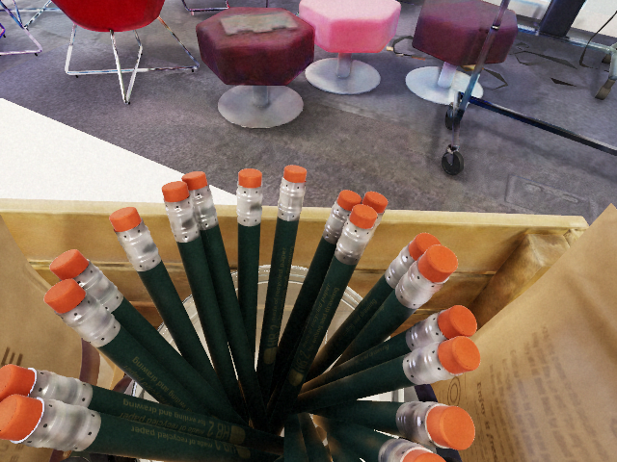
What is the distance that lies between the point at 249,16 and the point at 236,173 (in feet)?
2.449

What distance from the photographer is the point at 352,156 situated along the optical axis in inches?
63.03

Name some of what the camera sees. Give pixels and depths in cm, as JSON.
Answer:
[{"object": "dark maroon stool", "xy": [255, 38], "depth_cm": 146.1}, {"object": "pencil", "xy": [409, 371], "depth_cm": 8.1}]

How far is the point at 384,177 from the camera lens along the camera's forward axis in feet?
4.973

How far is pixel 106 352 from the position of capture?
86 millimetres

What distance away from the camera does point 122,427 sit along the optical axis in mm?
78

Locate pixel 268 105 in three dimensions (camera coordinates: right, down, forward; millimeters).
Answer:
(-209, -659, 1834)

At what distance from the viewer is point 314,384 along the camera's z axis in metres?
0.143

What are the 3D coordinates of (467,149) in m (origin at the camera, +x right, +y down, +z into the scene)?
(0.754, -0.387, 1.666)

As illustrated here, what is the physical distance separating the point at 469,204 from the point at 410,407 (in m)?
1.504

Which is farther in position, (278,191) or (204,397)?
(278,191)

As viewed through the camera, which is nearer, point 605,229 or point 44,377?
point 44,377

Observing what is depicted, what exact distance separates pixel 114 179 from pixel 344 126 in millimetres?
1490

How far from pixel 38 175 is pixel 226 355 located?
1.288 feet

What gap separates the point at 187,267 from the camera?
107mm

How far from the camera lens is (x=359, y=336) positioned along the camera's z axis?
112mm

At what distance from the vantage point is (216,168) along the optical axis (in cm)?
151.1
